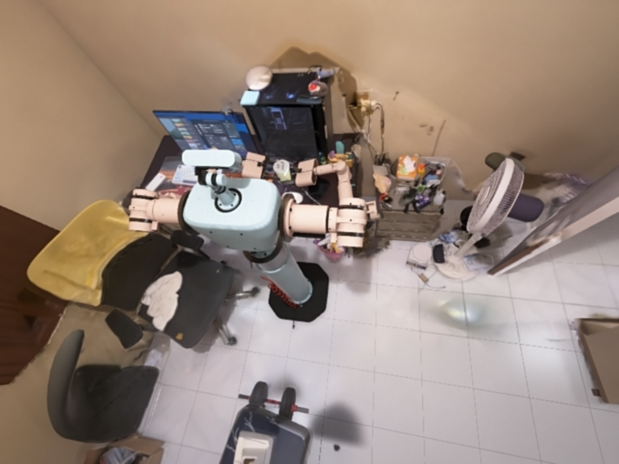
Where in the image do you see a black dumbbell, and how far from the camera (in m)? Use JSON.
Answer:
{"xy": [262, 394], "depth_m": 1.626}

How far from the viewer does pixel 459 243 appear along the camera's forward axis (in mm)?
1972

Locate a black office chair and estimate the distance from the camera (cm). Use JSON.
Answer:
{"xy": [125, 290], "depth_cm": 149.0}

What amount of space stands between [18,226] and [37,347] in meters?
0.59

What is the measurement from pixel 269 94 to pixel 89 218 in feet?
3.38

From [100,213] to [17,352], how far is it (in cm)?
72.1

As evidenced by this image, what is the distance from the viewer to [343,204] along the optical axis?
821 mm

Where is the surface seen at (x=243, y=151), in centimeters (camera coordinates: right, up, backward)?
(-40.7, 49.6, -160.0)

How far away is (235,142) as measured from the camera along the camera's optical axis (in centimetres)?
154.2

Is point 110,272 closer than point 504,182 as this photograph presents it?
No

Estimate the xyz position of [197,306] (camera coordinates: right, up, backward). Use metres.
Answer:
(-0.683, -0.453, -1.587)

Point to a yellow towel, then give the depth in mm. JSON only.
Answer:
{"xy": [64, 262], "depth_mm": 1187}

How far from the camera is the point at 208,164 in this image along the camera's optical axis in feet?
2.31

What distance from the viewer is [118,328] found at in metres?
1.32

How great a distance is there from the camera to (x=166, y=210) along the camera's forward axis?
3.005ft

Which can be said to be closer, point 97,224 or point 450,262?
point 97,224

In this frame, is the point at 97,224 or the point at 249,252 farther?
the point at 97,224

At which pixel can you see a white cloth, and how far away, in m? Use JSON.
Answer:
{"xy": [163, 290], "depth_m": 1.638}

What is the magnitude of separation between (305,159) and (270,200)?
0.86 meters

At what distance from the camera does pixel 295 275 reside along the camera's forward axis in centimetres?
147.0

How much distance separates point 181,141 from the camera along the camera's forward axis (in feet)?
5.34
